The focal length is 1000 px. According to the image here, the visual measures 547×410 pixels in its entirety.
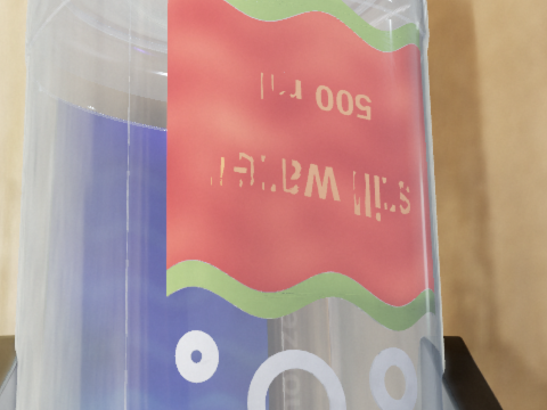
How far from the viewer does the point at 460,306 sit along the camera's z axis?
0.190 meters

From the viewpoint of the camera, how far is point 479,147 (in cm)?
19.0

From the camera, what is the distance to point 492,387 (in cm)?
17.9

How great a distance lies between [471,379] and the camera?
150 millimetres

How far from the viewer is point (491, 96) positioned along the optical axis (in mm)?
187

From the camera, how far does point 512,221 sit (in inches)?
7.03

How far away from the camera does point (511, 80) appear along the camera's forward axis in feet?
0.598

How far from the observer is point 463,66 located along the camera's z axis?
0.196 metres

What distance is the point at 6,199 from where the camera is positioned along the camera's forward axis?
199 millimetres
